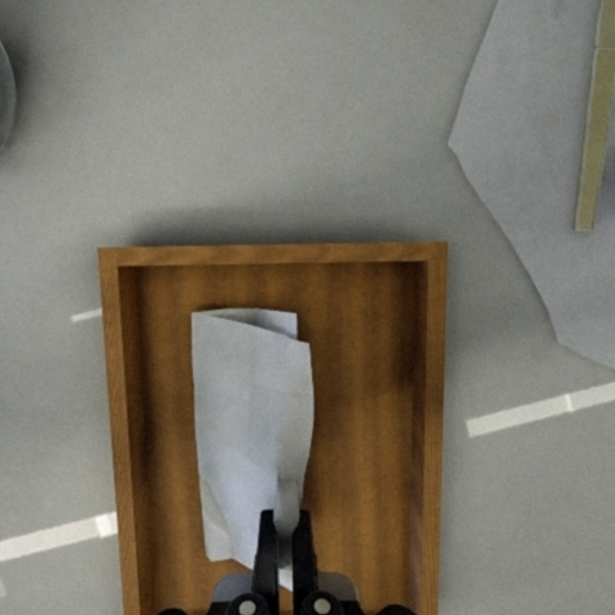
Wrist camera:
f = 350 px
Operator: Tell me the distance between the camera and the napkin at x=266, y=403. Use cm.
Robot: 15.4cm
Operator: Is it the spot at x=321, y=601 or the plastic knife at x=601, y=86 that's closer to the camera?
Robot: the spot at x=321, y=601
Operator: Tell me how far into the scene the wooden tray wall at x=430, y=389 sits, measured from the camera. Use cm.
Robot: 16.1cm
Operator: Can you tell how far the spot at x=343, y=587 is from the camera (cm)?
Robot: 11.2cm
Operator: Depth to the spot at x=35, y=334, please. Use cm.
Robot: 17.4cm
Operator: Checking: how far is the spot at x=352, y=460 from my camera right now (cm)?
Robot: 18.2cm
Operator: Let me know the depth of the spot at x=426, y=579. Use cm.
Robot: 17.3cm
